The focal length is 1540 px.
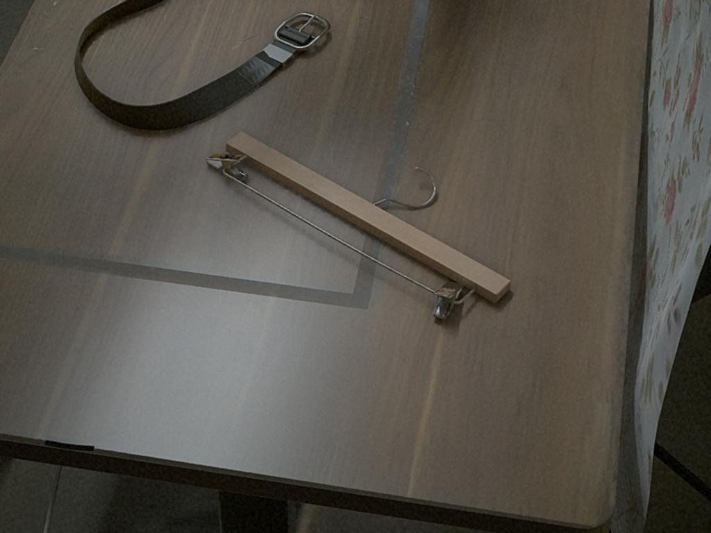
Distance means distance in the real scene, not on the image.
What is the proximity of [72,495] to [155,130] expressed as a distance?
897mm

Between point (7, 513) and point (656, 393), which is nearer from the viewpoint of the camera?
point (656, 393)

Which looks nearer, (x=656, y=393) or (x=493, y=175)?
(x=656, y=393)

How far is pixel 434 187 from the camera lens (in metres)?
1.63

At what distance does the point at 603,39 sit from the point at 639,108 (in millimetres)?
126

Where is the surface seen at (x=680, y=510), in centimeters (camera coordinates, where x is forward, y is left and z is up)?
(240.3, -50.7, -38.1)

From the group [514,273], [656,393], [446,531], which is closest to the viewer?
[656,393]

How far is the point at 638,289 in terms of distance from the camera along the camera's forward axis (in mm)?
1647

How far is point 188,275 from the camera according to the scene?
1.55 metres

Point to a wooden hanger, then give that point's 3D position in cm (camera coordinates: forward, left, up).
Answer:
(386, 225), at (158.5, -3.2, 4.2)

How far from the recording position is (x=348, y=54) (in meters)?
1.79

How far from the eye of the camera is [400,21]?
1.83 m

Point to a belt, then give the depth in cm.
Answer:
(253, 68), 175.9 cm

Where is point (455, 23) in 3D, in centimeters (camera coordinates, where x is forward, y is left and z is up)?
(183.3, -11.9, 28.9)

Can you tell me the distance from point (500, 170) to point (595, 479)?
40.7cm

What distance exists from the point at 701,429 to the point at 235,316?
4.017 feet

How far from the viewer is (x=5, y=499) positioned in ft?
7.87

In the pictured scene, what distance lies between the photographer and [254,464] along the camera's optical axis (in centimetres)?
139.8

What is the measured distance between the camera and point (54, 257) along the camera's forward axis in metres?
1.57
